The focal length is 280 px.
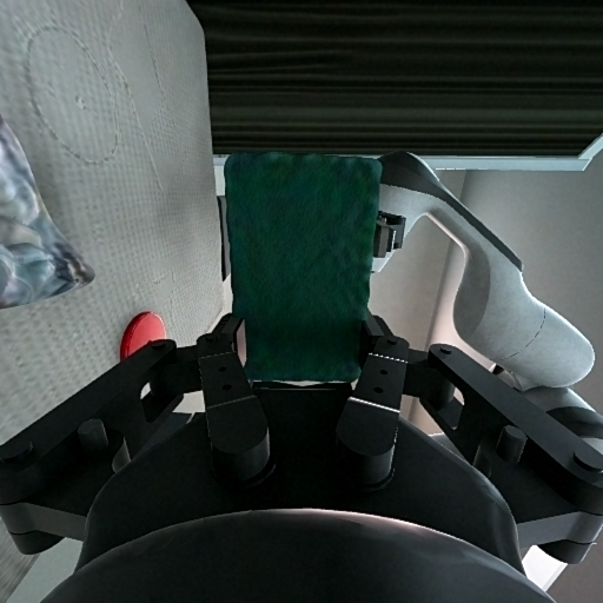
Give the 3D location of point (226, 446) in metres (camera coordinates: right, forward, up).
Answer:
(-0.015, 0.055, -0.028)

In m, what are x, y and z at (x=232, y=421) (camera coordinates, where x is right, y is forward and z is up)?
(-0.015, 0.061, -0.026)

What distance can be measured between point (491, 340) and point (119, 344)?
1.613 ft

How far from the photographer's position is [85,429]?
0.223ft

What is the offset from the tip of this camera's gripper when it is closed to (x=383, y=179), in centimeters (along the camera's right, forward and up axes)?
(10.8, 22.0, 17.4)

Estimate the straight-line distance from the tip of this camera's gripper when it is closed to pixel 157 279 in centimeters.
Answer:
35.0

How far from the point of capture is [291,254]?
122mm

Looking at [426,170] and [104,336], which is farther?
[426,170]

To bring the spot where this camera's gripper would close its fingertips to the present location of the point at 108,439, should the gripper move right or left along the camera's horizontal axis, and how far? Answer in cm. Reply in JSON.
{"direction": "left", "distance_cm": 5.1}

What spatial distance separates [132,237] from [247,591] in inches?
16.24

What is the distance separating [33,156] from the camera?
8.93 inches

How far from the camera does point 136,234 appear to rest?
1.204 ft

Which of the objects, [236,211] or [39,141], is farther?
[39,141]

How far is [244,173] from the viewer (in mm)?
112

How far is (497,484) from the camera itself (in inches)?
2.53

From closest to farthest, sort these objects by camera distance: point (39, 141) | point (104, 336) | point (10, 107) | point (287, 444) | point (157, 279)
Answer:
point (287, 444) → point (10, 107) → point (39, 141) → point (104, 336) → point (157, 279)

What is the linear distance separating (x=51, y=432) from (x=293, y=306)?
0.292 feet

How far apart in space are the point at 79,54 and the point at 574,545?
1.454 feet

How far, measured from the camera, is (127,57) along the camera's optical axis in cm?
33.4

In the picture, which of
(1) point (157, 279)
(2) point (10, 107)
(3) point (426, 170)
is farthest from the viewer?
(1) point (157, 279)

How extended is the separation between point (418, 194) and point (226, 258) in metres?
1.27

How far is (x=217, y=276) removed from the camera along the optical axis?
711mm

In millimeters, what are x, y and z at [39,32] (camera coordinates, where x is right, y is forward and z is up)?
(-211, 227, 216)

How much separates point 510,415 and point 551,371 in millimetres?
431

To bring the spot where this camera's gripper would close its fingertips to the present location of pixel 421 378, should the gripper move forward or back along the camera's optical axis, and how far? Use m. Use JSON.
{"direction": "back", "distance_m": 0.048}

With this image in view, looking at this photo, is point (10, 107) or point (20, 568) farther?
point (20, 568)

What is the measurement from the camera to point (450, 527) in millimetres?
50
